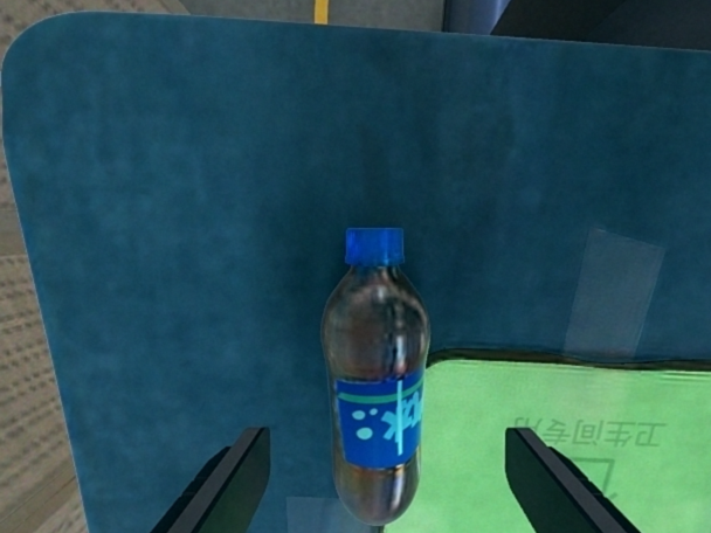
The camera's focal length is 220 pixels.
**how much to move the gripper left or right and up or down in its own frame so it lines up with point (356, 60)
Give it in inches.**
To line the gripper up with point (356, 60) in its own frame, it should move 0.6 in to the left and 7.3 in up.

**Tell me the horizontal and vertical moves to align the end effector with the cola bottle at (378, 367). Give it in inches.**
Along its own axes, the gripper should go toward the cola bottle at (378, 367) by 0.1 in to the left and 0.9 in up.

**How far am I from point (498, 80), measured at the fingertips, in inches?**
Measured at the fingertips, my distance to point (498, 80) is 7.6 in.

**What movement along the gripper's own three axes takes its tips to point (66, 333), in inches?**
I can touch point (66, 333) with my fingertips by moving 8.7 in to the left, 0.6 in up and 2.7 in forward.

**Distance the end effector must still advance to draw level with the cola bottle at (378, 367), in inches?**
Measured along the approach axis, the fingertips are short of the cola bottle at (378, 367) by 0.4 in.

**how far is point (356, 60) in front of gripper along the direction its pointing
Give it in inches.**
The approach depth from the fingertips to point (356, 60) is about 1.9 in.

